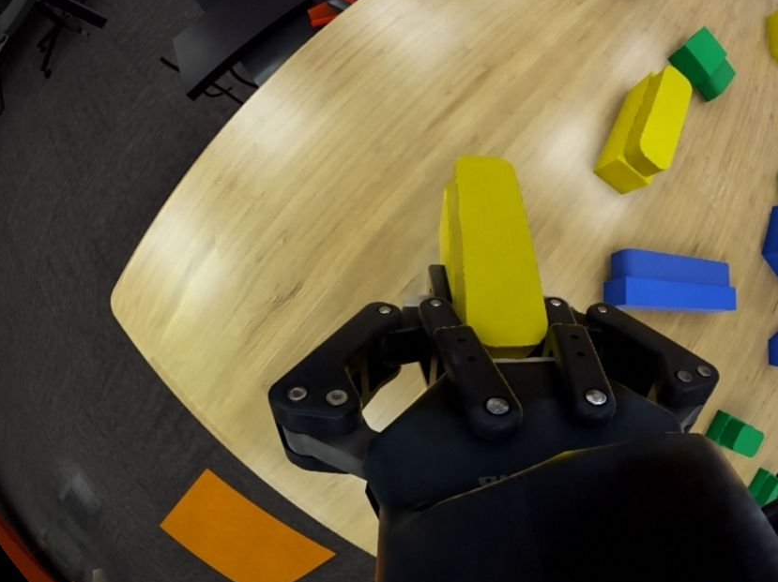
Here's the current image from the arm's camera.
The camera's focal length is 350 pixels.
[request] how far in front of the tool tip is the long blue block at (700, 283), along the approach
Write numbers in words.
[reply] Thirty-one millimetres.
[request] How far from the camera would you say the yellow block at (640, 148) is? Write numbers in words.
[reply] One hundred eighty-four millimetres.
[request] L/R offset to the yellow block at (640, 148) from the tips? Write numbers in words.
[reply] Right one hundred eleven millimetres.
